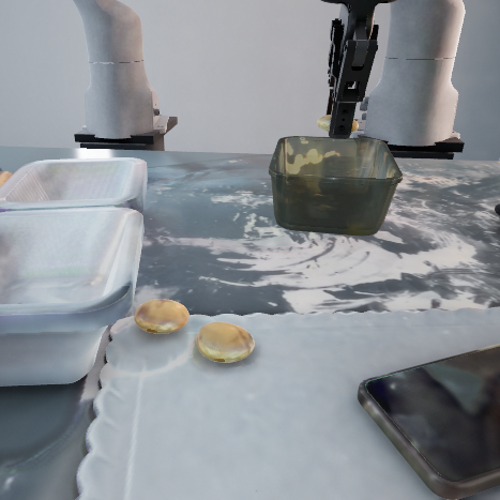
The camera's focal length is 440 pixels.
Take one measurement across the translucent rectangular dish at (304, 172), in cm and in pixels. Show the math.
Real size ≈ 12.1 cm
Edge pixels: (272, 183), (395, 188)
Size in pixels = √((395 - 272)² + (188 - 183)²) = 123 px
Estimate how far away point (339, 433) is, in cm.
24.5
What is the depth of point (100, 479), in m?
0.22
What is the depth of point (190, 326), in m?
0.34
